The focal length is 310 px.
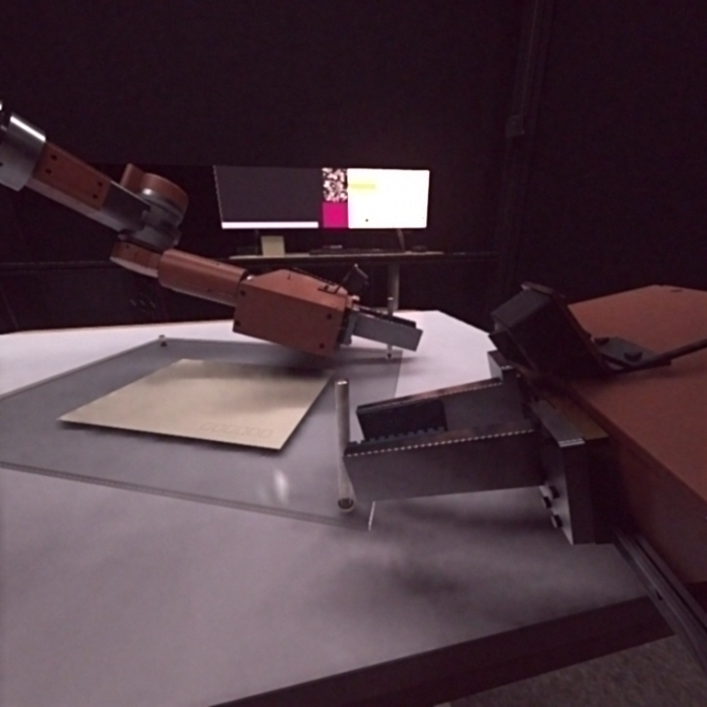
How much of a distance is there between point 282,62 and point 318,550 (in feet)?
4.963

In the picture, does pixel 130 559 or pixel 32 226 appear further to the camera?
pixel 32 226

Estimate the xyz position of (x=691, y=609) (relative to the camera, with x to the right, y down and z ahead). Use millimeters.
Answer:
(72, 55, 66)

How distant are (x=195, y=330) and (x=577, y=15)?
162.4 cm

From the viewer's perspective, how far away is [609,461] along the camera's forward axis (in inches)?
3.53

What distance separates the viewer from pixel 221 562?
12.9 centimetres

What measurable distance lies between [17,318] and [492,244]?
202.7cm

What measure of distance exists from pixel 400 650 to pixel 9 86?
1736mm

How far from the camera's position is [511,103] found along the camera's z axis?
1288mm

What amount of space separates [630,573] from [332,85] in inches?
59.76

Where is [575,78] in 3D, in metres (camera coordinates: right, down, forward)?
(0.782, -0.966, 1.083)

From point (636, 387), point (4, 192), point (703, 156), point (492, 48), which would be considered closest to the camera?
point (636, 387)

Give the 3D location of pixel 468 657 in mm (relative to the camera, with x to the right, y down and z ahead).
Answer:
(39, 104, 105)

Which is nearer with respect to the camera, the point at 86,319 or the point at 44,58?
the point at 44,58

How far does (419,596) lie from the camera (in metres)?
0.115

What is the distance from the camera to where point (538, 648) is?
0.112 metres

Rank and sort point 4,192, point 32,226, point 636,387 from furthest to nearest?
point 32,226 > point 4,192 > point 636,387

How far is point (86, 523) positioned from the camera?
0.148m

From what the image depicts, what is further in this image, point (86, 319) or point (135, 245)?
point (86, 319)

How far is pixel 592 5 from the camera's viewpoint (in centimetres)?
100.7

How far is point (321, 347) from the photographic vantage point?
264 mm

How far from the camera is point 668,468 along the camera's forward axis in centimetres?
6.6

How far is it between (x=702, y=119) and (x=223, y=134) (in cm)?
142.0
